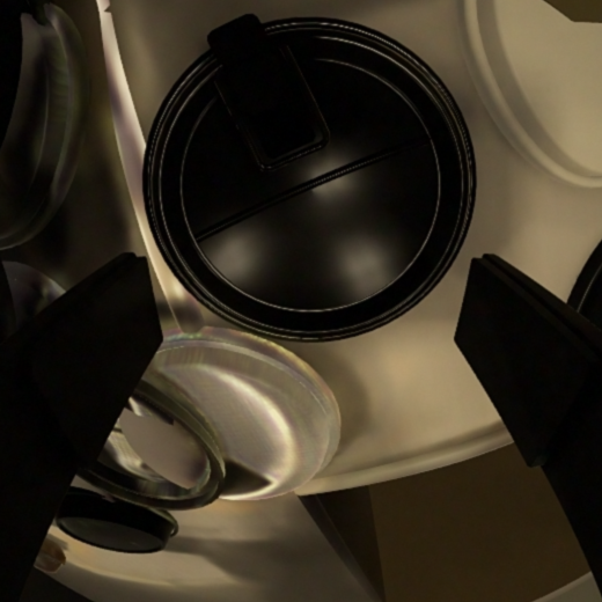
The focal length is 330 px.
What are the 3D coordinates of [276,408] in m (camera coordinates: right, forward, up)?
(-0.008, 0.100, -0.033)

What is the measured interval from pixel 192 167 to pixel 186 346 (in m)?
0.054

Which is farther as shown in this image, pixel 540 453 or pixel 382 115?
pixel 382 115

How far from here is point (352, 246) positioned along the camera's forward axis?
0.264 feet

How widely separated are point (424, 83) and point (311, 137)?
0.029m

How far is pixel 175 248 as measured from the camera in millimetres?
77

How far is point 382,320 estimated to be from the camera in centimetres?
8.5

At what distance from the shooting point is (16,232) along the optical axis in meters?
0.082

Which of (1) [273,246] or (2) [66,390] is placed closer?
(2) [66,390]

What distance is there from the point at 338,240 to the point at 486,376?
0.152 feet

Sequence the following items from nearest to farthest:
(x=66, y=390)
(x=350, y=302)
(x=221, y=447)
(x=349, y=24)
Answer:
(x=66, y=390) < (x=349, y=24) < (x=350, y=302) < (x=221, y=447)

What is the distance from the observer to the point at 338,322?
87mm

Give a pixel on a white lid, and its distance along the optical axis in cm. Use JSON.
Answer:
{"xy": [559, 68], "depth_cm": 5.4}

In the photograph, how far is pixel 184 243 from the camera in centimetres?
7.9

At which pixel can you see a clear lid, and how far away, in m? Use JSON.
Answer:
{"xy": [46, 163], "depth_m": 0.069}

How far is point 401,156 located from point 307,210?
0.085 ft

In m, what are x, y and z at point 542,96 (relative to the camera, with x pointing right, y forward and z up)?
(0.063, 0.059, 0.053)

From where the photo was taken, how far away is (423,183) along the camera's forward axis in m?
0.074

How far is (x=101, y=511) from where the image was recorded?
132 mm
